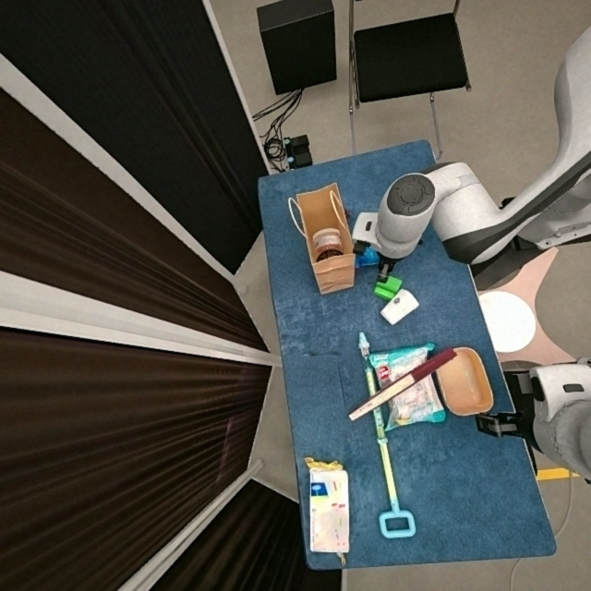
1. How far does the camera sit from the light brown container at (463, 395)?
84.1cm
2. How far does the camera sit from the white paper cup at (404, 307)?
87.1cm
3. How far does the camera sit from the green block at (382, 288)?
92.3cm
4. How far does the camera sit from the brown paper bag at (319, 209)?
86.7cm
5. How far does the camera sit from the spot at (309, 194)?
79.2cm
6. How far does the camera sit from the spot at (162, 250)?
85.6cm
